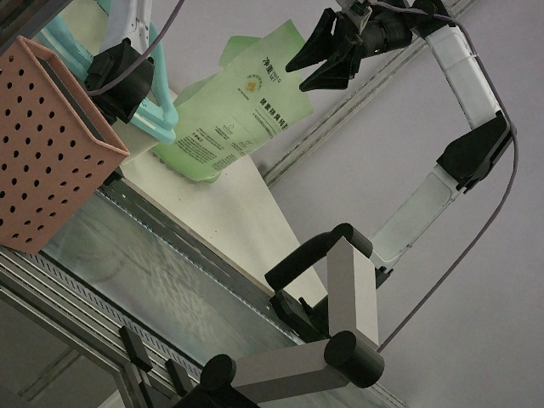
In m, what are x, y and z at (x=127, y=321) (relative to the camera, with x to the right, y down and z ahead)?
(-0.187, 0.152, 2.493)

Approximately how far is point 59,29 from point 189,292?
438 mm

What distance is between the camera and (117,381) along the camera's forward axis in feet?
7.775

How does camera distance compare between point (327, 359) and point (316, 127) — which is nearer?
point (327, 359)

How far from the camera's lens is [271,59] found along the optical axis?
3.290 metres

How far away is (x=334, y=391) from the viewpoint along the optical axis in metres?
3.074

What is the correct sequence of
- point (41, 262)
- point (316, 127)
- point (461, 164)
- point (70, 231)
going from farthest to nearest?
1. point (316, 127)
2. point (461, 164)
3. point (70, 231)
4. point (41, 262)

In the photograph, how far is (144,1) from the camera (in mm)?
2915

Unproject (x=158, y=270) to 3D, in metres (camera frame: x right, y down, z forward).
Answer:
(-0.163, 0.096, 2.763)

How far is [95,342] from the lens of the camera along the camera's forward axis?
2344mm

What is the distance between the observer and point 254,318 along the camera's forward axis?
9.860 feet

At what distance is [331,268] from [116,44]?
701mm

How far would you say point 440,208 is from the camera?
3.160 meters

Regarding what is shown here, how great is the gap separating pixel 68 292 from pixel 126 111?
0.521 meters

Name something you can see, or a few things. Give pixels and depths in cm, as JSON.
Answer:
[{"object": "salmon basket", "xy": [51, 104], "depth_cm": 229.7}]

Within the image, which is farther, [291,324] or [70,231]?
[291,324]

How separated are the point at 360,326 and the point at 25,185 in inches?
17.04

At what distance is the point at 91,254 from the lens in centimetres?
255.8
